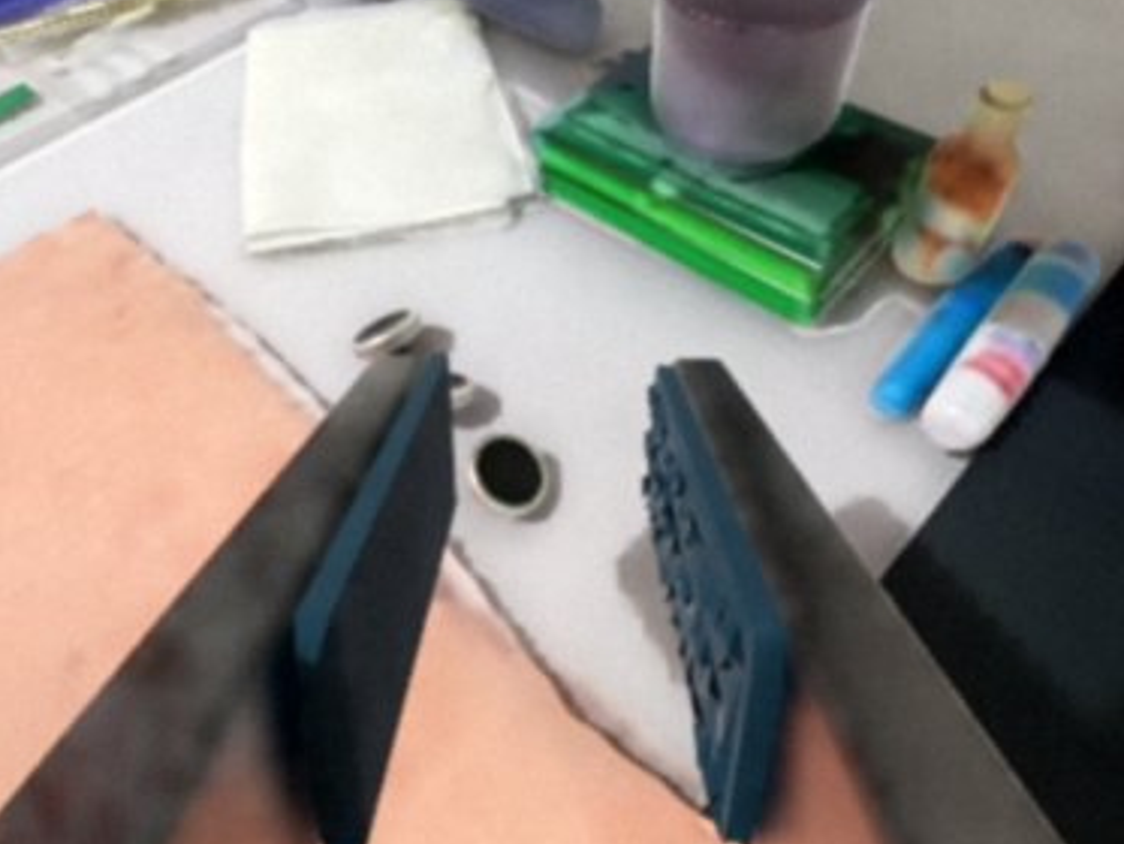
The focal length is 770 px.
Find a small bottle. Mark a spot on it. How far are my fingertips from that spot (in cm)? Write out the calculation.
Where the fingertips would meet: at (548, 431), depth ≈ 9.6 cm
Small bottle: at (947, 236), depth ≈ 16.7 cm
Forward = object depth - fingertip depth = 16.7 - 9.6 = 7.1 cm
Right of the fingertips ≈ 8.4 cm
Down from the fingertips ≈ -4.7 cm
Distance = √(forward² + right² + down²) = √(7.1² + 8.4² + (-4.7)²) = 12.0 cm
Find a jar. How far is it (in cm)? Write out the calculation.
Location: (733, 91)
Edge pixels: (654, 36), (855, 53)
Span in pixels = √((855 - 654)² + (53 - 36)²) = 202 px
Physical span ≈ 4.2 cm
Distance from the camera = focal length × physical span / span in pixels = 770 × 4.2 / 202 = 16.0 cm
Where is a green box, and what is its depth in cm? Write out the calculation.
Location: (598, 155)
Edge pixels: (570, 99), (888, 241)
Span in pixels = √((888 - 570)² + (241 - 99)²) = 348 px
Physical span ≈ 8.4 cm
Distance from the camera = focal length × physical span / span in pixels = 770 × 8.4 / 348 = 18.6 cm
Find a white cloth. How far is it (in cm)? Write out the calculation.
Location: (390, 94)
Edge pixels: (244, 140), (505, 93)
Span in pixels = √((505 - 244)² + (140 - 93)²) = 265 px
Physical span ≈ 7.4 cm
Distance from the camera = focal length × physical span / span in pixels = 770 × 7.4 / 265 = 21.5 cm
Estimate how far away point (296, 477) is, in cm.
6.1
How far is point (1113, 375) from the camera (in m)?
0.16
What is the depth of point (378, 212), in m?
0.20
